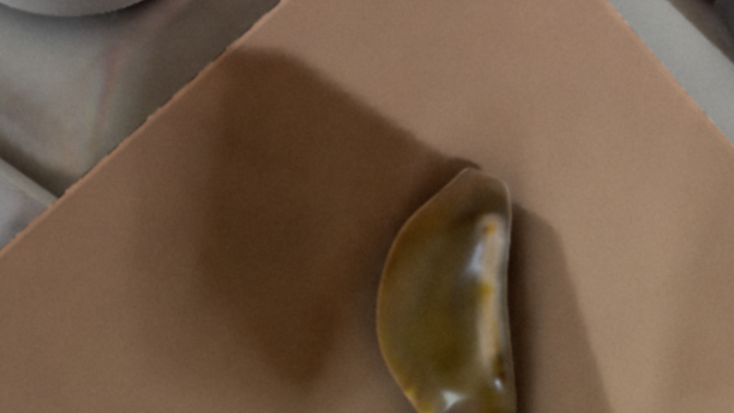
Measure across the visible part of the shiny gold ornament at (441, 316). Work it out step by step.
Physical span: about 1.5 cm
Opposite edges: (377, 318), (508, 314)
Apparent span = sqrt((508 - 377)^2 + (318 - 314)^2) = 131 px
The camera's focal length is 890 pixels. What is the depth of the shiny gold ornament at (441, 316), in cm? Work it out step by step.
Distance = focal length * physical span / apparent span = 890 * 1.5 / 131 = 10.2 cm
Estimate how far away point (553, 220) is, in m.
0.104
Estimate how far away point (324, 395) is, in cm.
10.4
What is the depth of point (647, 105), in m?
0.103
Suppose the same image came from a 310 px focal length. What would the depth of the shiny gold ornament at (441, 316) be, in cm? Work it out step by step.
Distance = focal length * physical span / apparent span = 310 * 1.5 / 131 = 3.5 cm
